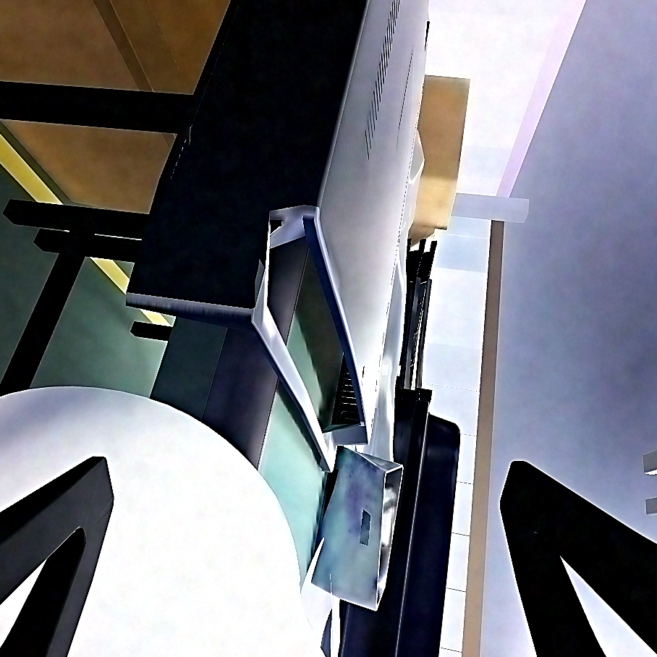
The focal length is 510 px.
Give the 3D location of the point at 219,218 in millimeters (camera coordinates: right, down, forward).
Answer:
(-29, -30, 136)

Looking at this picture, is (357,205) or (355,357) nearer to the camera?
(357,205)

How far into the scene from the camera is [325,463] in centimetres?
34.8

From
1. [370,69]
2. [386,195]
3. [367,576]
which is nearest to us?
[370,69]

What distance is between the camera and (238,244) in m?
0.132

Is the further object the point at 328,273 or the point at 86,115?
the point at 86,115

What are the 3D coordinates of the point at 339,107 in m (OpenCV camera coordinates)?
(0.003, -0.065, 0.148)

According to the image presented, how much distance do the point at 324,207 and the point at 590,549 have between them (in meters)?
0.101

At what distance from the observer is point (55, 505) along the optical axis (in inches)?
3.46

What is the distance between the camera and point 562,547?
0.293 feet

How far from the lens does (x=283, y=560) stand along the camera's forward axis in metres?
0.196

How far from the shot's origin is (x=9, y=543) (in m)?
0.075

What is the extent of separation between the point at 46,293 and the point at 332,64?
91.1cm

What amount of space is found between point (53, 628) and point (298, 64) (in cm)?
15.6

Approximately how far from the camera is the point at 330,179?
0.144 metres

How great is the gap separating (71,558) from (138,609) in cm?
6.2

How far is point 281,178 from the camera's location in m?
0.139
